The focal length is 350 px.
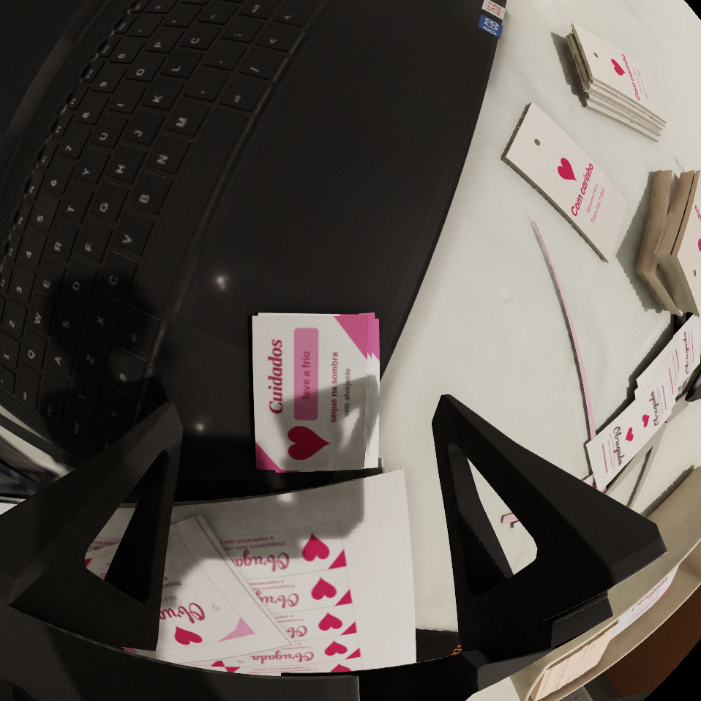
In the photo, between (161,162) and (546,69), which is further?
(546,69)

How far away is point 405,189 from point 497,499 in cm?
17.0

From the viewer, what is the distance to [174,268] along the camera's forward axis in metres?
0.12

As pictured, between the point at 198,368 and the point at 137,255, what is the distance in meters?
0.06

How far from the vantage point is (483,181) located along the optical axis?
14.8cm

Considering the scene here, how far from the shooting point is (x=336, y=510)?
5.68 inches

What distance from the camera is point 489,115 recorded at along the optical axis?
0.469ft

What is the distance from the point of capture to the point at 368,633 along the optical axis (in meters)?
0.15

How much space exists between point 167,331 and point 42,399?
8.4 cm

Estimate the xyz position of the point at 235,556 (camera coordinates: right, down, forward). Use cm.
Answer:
(-5.0, 9.8, 13.7)

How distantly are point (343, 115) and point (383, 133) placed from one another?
1.9 centimetres

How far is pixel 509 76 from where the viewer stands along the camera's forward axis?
0.14 meters

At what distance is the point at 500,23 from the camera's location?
4.82 inches

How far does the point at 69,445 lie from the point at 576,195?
0.30m

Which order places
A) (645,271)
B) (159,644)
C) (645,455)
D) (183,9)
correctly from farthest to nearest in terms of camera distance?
(645,455), (645,271), (159,644), (183,9)

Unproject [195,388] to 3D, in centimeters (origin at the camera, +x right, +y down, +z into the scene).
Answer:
(-6.3, 1.6, 13.2)

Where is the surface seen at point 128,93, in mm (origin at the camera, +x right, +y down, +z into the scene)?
(-99, -120, 105)

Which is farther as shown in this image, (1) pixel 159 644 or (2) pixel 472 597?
(1) pixel 159 644

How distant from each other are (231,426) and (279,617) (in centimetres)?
11.1

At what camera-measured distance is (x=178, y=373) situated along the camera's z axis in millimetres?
131

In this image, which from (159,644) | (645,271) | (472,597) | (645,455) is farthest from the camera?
(645,455)

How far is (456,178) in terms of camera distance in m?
0.13

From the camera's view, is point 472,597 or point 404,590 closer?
point 472,597
